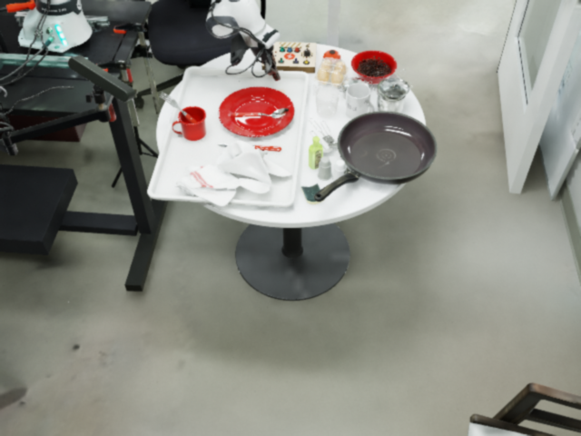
> How wide is the clear measuring cup at column 321, row 94, so I know how far to open the claw in cm?
8 centimetres
> Length of the clear measuring cup at column 321, row 94 (longest side) in cm?
11 centimetres
